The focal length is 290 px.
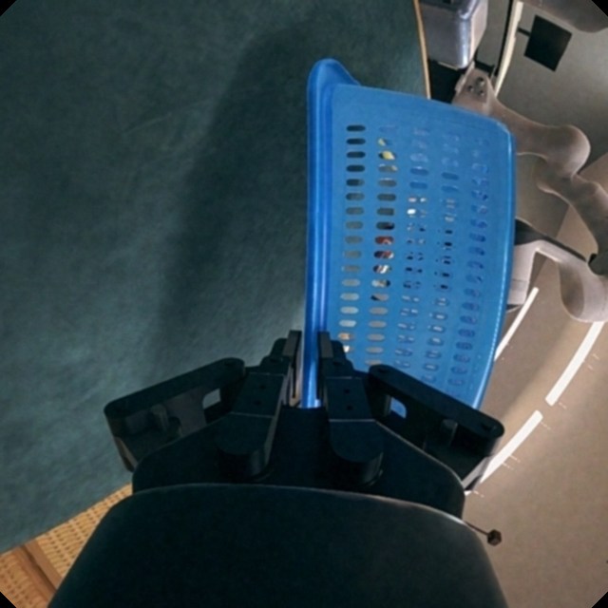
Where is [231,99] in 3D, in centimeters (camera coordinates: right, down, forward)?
(-4.6, -12.8, 14.6)

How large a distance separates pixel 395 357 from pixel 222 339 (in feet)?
0.722

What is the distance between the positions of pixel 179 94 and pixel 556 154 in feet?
2.619

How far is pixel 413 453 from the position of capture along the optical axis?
0.065 metres

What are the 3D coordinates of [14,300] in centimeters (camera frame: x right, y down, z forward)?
(-15.0, -0.2, 9.6)

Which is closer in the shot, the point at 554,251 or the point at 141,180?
the point at 141,180

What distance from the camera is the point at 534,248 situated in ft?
1.318

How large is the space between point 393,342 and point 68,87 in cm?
20.4

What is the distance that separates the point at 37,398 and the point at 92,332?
6.7cm

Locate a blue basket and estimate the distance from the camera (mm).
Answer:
[446,161], 242 mm

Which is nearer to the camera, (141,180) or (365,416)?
(365,416)

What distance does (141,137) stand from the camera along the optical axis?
11.6 cm

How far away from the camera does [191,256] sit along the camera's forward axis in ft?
0.673

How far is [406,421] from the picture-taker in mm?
93

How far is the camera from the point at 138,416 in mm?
74

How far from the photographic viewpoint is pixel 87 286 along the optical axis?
137mm

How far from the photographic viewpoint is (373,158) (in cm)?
13.0

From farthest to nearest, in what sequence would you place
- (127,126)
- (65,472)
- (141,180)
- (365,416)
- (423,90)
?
(423,90) → (65,472) → (141,180) → (127,126) → (365,416)
